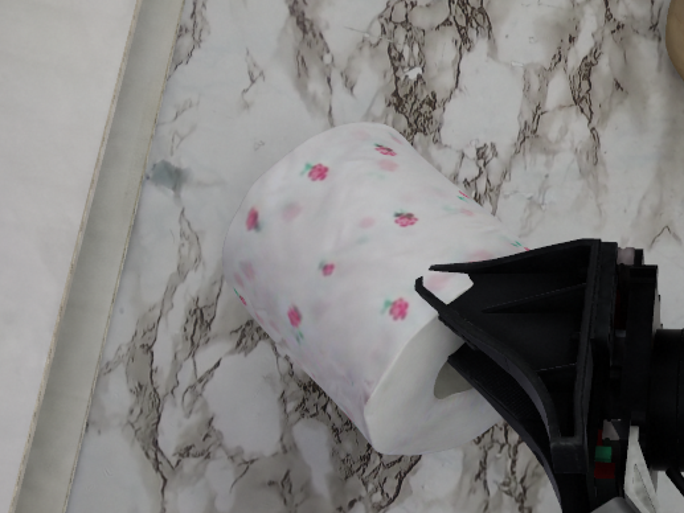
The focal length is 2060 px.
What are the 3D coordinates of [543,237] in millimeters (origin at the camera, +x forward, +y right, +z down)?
(1096, 107, -10)

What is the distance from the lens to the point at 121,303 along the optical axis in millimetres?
1059

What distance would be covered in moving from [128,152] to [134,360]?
0.110 meters

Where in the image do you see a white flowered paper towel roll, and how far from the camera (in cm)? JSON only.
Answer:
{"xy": [316, 230], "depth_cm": 88.8}

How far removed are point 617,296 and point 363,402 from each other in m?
0.114

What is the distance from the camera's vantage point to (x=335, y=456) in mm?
1050

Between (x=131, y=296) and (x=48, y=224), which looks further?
(x=131, y=296)

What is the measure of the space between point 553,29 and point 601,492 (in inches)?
15.81

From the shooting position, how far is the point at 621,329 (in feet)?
2.752

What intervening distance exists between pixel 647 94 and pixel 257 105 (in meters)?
0.215

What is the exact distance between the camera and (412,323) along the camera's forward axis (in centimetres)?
85.0

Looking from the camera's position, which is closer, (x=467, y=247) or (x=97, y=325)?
(x=467, y=247)

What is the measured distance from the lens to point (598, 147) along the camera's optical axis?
1115 millimetres

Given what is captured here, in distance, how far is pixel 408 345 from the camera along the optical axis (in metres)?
0.850

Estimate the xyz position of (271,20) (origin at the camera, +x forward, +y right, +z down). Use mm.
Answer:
(1113, -38, -127)

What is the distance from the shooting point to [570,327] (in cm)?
82.7

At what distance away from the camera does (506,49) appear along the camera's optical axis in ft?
3.689

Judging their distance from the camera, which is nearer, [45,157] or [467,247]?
[45,157]
